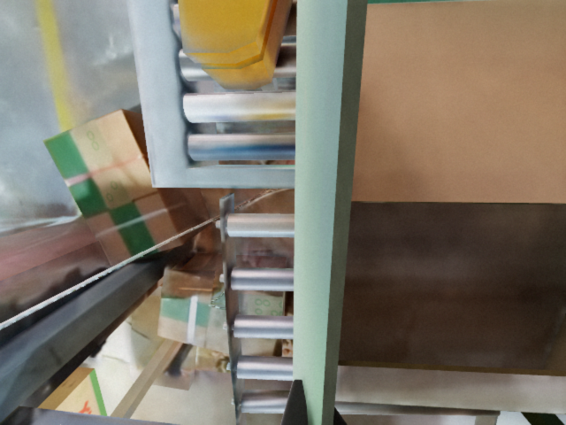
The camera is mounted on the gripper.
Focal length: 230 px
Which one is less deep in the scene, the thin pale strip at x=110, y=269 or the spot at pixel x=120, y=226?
The thin pale strip at x=110, y=269, it seems.

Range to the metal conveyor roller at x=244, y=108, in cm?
About 22.8 centimeters from the camera.

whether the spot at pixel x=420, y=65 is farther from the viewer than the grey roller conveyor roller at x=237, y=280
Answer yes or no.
no

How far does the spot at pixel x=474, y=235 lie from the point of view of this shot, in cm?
Looks like 14.6 centimeters.

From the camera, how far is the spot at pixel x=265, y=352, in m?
Approximately 0.829 meters.

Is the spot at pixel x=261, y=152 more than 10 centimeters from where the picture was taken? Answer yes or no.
yes

